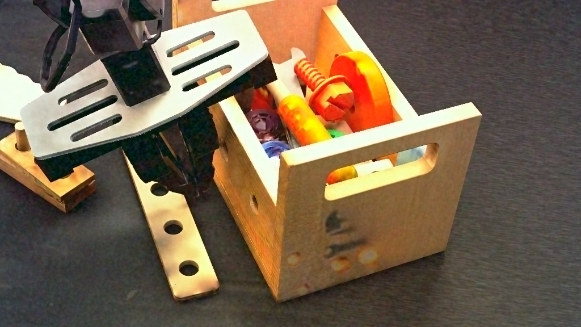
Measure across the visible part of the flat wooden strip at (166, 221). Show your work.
Real size ~ 3.0 cm
Edges: (149, 228), (191, 213)
Size in pixels = sqrt((191 - 149)**2 + (228 - 213)**2) = 45 px
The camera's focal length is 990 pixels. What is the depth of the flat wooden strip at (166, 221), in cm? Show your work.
Depth = focal length * real size / size in pixels = 990 * 3.0 / 45 = 66.0 cm
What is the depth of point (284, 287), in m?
0.631
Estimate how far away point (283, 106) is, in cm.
66.8
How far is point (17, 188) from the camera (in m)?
0.694
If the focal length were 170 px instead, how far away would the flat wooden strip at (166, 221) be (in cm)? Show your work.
Depth = focal length * real size / size in pixels = 170 * 3.0 / 45 = 11.3 cm
